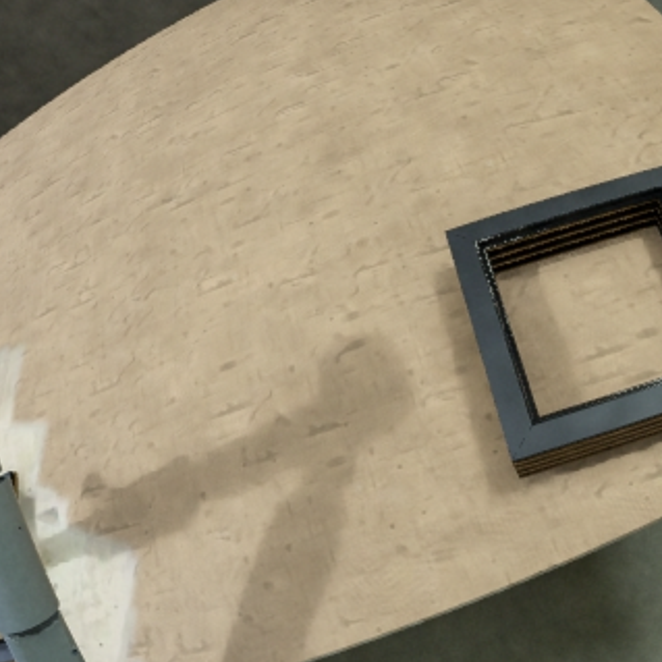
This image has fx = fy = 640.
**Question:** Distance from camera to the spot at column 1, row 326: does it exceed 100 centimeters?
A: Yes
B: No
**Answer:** B

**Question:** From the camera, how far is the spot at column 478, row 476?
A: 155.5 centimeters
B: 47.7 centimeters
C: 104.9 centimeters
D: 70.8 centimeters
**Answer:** B

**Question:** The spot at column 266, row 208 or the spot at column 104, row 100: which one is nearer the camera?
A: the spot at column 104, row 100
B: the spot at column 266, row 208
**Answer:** B

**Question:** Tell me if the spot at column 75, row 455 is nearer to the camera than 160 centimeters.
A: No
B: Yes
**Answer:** B

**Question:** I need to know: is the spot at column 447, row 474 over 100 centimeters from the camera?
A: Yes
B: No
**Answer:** B

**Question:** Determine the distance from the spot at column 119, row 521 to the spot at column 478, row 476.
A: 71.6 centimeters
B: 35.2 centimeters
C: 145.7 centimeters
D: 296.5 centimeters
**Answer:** B

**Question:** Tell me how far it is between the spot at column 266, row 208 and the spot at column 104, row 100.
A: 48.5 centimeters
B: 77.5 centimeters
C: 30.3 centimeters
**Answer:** A

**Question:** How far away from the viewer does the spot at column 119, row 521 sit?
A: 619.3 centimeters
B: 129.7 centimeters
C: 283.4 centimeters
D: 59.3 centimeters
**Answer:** D

